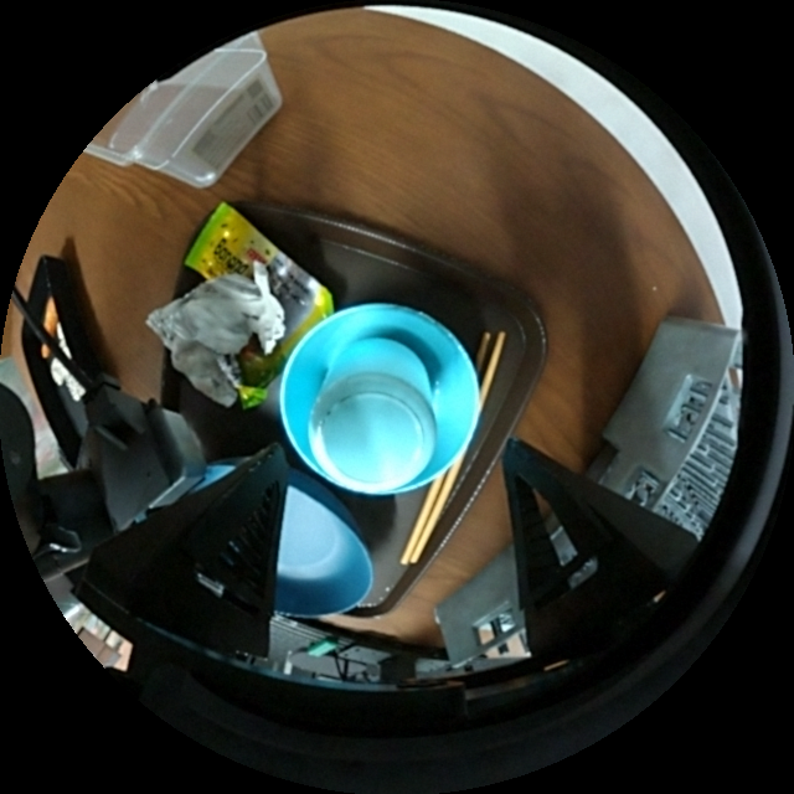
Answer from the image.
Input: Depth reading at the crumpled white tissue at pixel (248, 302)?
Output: 14.6 centimetres.
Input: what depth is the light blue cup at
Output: 11.6 centimetres.
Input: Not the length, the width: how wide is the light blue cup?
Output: 5.6 centimetres.
